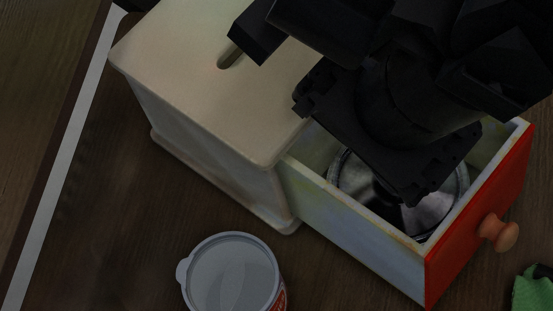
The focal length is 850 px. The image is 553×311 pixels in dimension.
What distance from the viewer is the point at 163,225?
643 millimetres

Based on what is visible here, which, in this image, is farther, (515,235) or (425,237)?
(425,237)

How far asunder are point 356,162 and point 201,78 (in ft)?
0.418

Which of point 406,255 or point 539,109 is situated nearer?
point 406,255

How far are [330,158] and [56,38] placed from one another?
211 mm

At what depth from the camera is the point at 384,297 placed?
0.588 metres

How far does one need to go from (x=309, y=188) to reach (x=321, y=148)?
0.062 meters

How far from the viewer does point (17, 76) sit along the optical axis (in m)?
0.569

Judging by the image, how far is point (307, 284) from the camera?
602 mm

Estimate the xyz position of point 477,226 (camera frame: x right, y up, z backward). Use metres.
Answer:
(0.130, -0.046, -0.550)

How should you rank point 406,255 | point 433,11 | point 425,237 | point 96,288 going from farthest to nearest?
point 96,288
point 425,237
point 406,255
point 433,11

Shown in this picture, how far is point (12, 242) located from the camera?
0.506 m

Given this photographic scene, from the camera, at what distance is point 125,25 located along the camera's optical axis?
745 millimetres

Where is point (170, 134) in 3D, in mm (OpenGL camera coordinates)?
(-81, 16, -647)

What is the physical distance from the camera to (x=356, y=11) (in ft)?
1.245

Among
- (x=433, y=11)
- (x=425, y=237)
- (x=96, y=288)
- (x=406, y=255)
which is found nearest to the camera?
(x=433, y=11)

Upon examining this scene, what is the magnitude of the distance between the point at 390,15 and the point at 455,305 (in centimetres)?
28.0

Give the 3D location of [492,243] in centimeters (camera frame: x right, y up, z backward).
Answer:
(15.1, -6.2, -59.5)

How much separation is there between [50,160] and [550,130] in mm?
359

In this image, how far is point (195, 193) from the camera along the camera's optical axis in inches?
25.65

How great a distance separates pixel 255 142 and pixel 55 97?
0.446ft

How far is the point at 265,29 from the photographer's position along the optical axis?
0.447 m
